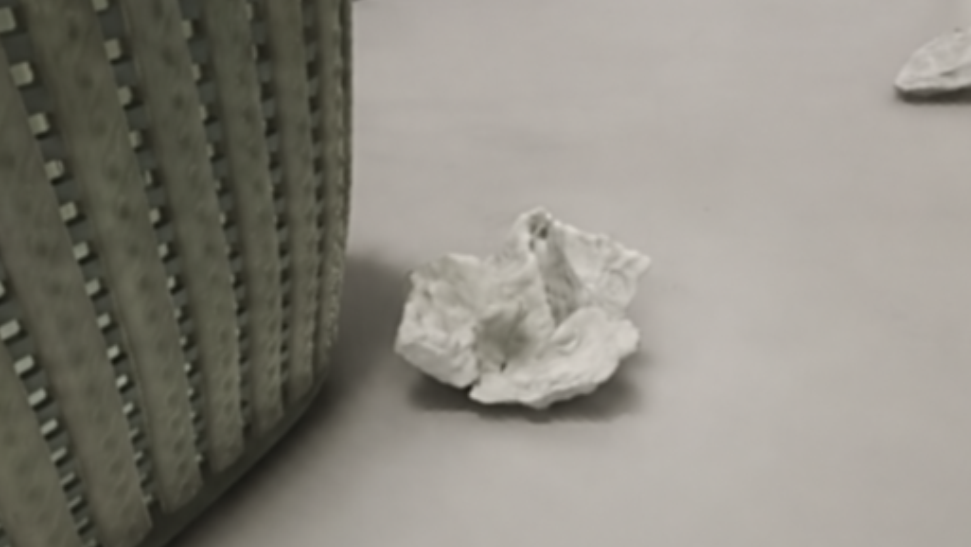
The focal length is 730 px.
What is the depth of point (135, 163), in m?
0.088
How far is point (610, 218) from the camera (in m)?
0.218
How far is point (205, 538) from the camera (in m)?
0.124
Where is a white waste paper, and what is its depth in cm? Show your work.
Pixel: (555, 265)
Opposite edges: (403, 289), (628, 321)
Apparent size = √((628 - 403)² + (321 - 289)²) = 227 px
Actual size ≈ 4.7 cm
Depth = focal length × actual size / apparent size = 730 × 4.7 / 227 = 15.1 cm
